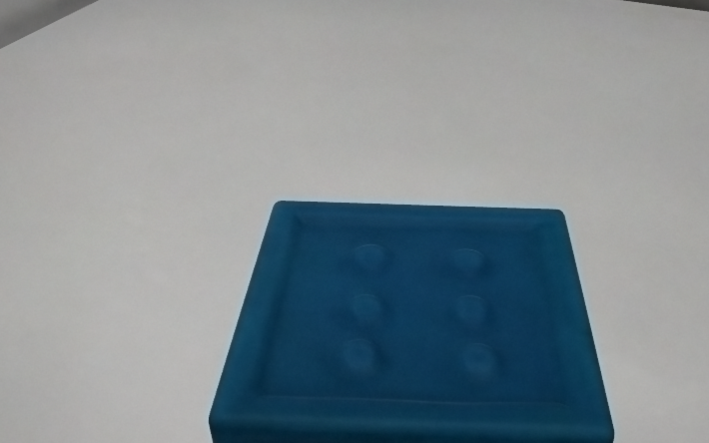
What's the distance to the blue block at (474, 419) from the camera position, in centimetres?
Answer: 10.0
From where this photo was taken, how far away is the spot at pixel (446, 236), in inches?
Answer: 5.3
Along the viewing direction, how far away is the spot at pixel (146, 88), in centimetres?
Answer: 68.7
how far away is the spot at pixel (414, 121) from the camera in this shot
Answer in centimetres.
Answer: 62.8
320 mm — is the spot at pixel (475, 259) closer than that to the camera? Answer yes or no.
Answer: yes
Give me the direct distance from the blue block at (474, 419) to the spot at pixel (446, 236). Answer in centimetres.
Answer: 4.3
